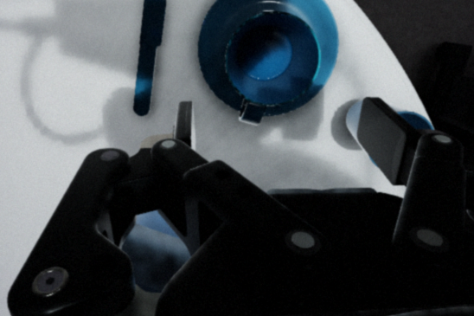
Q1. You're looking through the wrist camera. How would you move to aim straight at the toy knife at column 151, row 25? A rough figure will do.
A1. Left: 7 cm; up: 2 cm

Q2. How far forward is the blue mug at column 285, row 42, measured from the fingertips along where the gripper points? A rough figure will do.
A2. 10 cm

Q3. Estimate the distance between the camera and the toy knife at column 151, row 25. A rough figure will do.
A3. 26 cm

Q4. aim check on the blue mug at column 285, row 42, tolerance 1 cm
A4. No

